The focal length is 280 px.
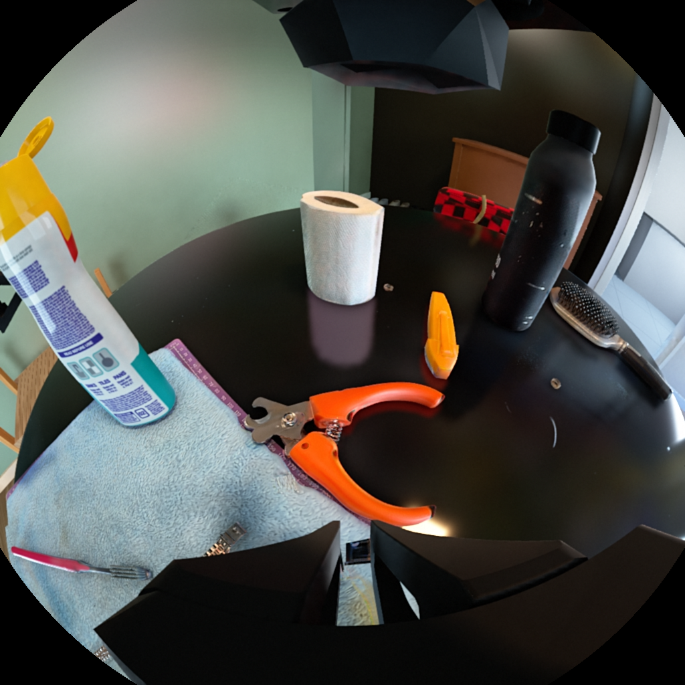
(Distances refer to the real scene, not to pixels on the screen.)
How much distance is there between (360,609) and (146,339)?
31.0cm

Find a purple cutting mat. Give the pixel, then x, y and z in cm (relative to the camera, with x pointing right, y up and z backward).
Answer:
(180, 352), at (-15.7, -1.0, -23.4)

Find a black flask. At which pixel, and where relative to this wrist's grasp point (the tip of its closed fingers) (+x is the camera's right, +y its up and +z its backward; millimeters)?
(555, 221), offset (175, 173, -83)

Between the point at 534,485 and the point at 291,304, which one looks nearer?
the point at 534,485

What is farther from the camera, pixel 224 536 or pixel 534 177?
pixel 534 177

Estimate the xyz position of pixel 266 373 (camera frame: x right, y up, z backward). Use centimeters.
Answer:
(-6.4, -2.6, -22.6)

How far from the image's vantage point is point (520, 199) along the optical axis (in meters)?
0.19

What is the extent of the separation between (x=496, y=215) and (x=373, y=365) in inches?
18.13

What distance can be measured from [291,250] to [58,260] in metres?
0.31

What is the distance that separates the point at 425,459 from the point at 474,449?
0.04m

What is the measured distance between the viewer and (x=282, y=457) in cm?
17.4

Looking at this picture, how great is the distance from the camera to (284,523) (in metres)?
0.14

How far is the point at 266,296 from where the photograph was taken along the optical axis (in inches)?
11.62

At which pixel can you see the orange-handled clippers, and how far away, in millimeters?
(324, 410), 189 millimeters

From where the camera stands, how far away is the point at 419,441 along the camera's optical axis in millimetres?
186

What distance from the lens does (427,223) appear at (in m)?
0.45

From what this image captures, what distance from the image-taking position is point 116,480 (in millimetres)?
142

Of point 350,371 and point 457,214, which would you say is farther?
point 457,214

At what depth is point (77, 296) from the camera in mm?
96

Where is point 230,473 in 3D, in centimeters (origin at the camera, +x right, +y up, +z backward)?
(-7.5, -8.8, -16.0)

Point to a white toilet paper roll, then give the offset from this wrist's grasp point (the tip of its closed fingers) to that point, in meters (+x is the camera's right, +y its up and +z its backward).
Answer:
(329, 215), offset (-0.016, 0.178, -0.132)
